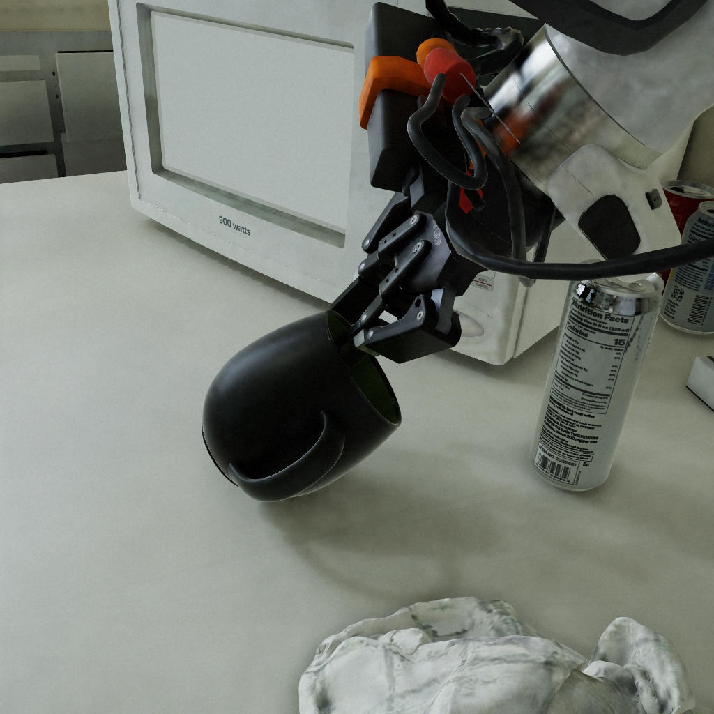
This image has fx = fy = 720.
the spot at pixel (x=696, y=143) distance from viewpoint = 81 centimeters
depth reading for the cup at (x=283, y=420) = 42 centimeters
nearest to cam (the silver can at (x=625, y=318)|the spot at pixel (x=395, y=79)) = The spot at pixel (x=395, y=79)
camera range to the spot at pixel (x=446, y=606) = 40 centimeters
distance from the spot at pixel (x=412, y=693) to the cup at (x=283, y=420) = 17 centimeters
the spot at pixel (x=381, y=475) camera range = 51 centimeters
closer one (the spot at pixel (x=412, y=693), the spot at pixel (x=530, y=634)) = The spot at pixel (x=412, y=693)
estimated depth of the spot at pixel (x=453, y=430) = 56 centimeters
